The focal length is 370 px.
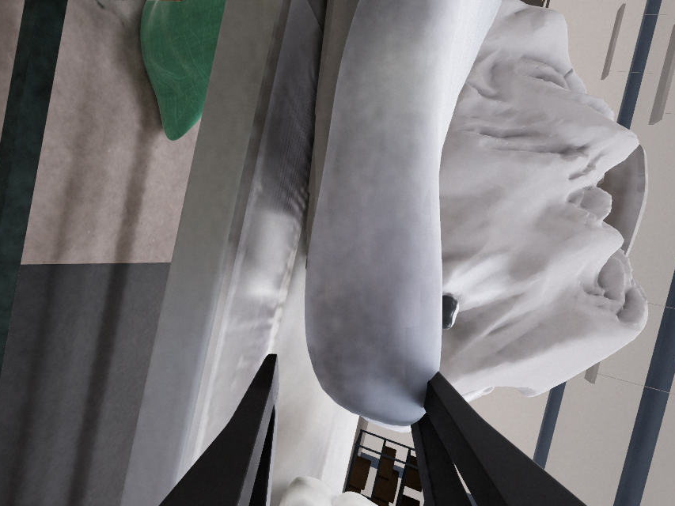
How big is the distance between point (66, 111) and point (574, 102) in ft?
3.202

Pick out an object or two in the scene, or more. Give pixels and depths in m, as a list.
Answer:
- foam insert (355, 226): 0.103 m

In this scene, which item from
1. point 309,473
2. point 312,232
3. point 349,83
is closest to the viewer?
point 312,232

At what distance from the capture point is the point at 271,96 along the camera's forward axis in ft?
0.646

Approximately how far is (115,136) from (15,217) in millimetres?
445

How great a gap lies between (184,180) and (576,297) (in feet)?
3.838

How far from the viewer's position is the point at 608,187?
684 millimetres

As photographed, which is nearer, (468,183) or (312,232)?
(312,232)

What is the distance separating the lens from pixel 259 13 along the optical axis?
0.188m

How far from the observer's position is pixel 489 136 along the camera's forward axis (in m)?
0.452

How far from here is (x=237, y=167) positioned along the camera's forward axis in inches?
7.37

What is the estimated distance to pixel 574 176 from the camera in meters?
0.444

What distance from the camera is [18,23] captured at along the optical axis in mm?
676

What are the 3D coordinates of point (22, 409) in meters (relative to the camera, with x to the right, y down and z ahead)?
(-0.772, 0.382, 0.847)

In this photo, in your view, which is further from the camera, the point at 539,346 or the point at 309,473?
the point at 309,473

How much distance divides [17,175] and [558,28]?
2.676 feet

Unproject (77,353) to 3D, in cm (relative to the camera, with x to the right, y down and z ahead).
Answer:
(-72.0, 27.6, 96.6)

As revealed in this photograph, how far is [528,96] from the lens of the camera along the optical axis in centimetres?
47.2
